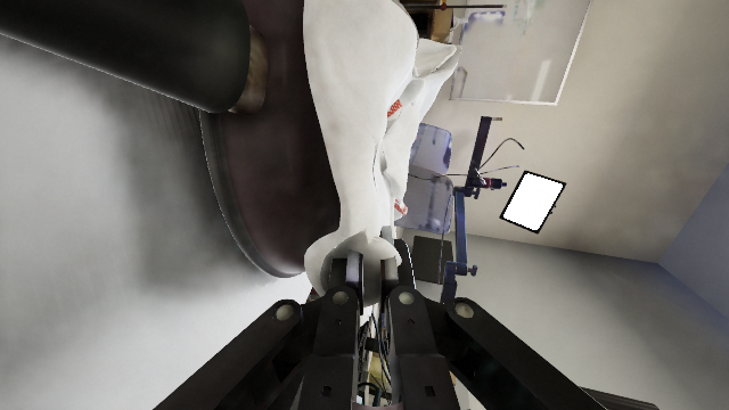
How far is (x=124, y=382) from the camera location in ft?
0.39

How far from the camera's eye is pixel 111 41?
2.61 inches

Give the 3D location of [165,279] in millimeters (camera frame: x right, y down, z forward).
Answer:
(-105, 39, 130)

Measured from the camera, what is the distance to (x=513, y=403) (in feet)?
0.22

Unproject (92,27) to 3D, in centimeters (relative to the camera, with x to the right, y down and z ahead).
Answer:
(-7.0, -4.5, 6.3)

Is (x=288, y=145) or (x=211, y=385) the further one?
(x=288, y=145)

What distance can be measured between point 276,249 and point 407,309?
0.11 m

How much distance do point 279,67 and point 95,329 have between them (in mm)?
139

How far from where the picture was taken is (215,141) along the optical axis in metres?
0.12

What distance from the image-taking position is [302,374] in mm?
291

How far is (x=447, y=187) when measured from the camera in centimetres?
152.2

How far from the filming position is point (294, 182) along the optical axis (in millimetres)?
136

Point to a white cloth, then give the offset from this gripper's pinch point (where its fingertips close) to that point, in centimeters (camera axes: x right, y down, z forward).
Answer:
[347, 59], offset (-0.9, -6.9, -4.1)

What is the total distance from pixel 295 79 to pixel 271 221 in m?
0.08

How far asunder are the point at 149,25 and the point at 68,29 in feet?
0.06

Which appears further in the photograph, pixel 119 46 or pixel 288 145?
pixel 288 145

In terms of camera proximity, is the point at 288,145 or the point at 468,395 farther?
the point at 468,395

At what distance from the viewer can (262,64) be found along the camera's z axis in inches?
4.42
